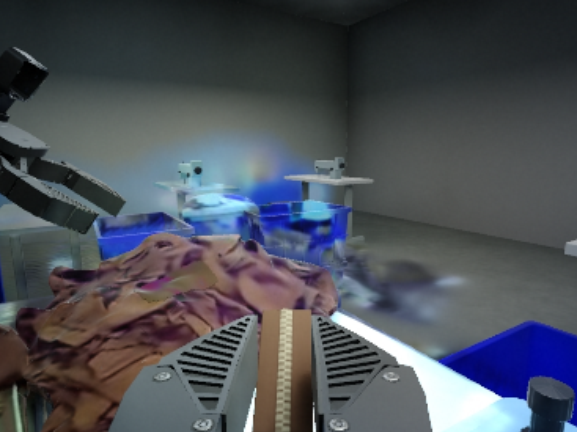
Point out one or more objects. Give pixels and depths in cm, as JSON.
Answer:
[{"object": "crumpled brown fabric", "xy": [84, 325], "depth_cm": 57.7}]

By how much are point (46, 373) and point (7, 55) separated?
16.01 inches

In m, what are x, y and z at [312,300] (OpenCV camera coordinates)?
(0.047, 0.168, 0.751)

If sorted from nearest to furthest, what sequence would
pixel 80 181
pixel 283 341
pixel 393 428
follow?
pixel 393 428 → pixel 283 341 → pixel 80 181

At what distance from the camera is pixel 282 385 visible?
0.509 feet

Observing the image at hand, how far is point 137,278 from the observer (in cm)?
71.8

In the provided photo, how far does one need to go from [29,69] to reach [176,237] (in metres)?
0.391

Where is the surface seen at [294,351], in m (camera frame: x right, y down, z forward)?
(0.003, 0.059, 0.167)

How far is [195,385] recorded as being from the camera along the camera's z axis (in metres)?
0.109

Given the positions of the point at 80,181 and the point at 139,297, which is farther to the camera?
the point at 139,297

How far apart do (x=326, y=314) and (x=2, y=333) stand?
0.525m

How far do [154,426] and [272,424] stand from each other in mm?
68

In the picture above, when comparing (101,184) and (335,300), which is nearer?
(101,184)

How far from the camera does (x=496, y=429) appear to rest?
16.8 centimetres

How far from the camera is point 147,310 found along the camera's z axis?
1.898 ft

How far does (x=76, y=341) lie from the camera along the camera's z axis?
0.548 meters

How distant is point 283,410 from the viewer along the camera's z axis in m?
0.148

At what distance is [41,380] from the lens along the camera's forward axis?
53.1cm
